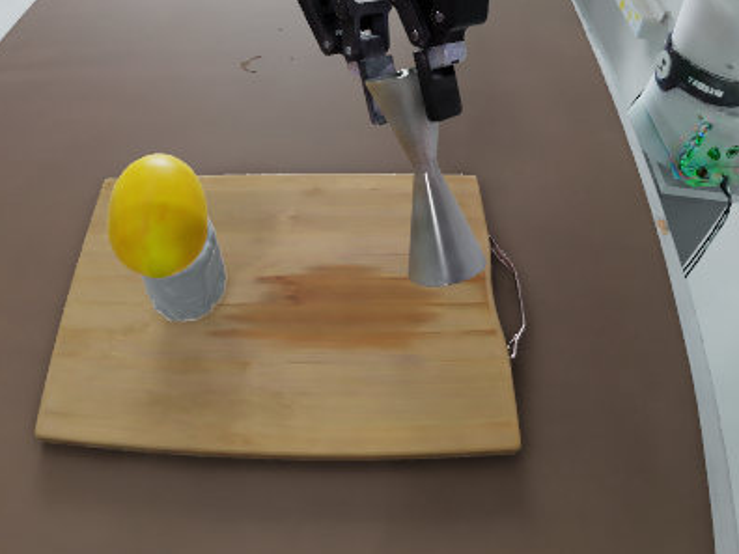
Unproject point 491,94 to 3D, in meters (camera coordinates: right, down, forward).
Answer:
(0.130, -0.192, 0.575)

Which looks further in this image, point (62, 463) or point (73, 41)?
point (73, 41)

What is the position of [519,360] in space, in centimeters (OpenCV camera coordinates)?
(10.9, 6.1, 40.4)

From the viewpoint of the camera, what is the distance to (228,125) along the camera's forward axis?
53.1cm

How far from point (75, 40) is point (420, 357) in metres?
0.593

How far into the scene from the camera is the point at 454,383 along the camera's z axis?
0.378m

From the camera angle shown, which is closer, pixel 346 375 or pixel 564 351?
pixel 346 375

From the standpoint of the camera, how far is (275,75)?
579 millimetres

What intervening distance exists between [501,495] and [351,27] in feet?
0.977

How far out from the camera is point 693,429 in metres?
0.375

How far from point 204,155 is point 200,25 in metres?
0.242

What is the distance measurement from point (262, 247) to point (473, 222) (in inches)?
6.63

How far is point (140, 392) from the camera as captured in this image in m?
0.362

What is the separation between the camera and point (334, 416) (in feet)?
1.186

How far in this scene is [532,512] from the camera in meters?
0.342

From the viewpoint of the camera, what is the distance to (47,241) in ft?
1.463

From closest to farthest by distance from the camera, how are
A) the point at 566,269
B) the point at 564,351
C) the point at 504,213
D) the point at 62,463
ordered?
the point at 62,463
the point at 564,351
the point at 566,269
the point at 504,213
